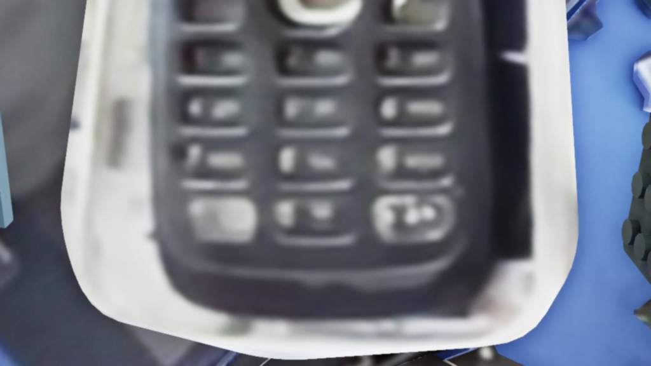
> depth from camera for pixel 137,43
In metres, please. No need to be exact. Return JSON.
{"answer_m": 0.10}
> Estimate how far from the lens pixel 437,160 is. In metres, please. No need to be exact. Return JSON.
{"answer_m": 0.10}
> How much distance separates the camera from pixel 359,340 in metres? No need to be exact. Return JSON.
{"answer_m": 0.09}
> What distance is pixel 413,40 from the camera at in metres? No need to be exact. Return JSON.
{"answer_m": 0.10}
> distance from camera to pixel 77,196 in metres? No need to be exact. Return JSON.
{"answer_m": 0.10}
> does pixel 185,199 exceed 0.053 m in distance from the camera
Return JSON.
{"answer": true}
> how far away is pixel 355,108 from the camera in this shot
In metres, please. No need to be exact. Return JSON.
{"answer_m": 0.10}
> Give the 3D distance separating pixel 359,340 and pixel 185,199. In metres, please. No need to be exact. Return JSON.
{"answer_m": 0.03}
